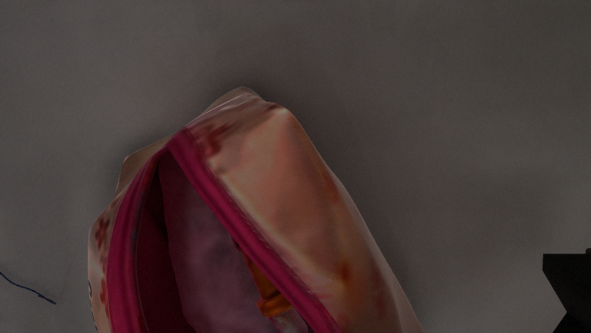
For the next grasp on point (14, 281), shift left or shift right? Tell me briefly.
I'd say left.

What is the two-direction offset between the gripper axis and point (363, 116)? Use centimeters. Tell me briefly.
Move the gripper 3cm right and 3cm up.

Looking through the gripper camera, what's the vertical distance between the gripper's aim line and point (212, 4)? Use centimeters. Tell me briefly.
It's 7cm up.

Before grasping point (212, 4), should you move the gripper right?
no

Tell me the distance from the camera to point (212, 4). Use centimeters. Tell me briefly.
That's 22cm.

How far forward until the jaws are level with point (363, 116)? Use centimeters. Tell me briefly.
12cm in the pointing direction.

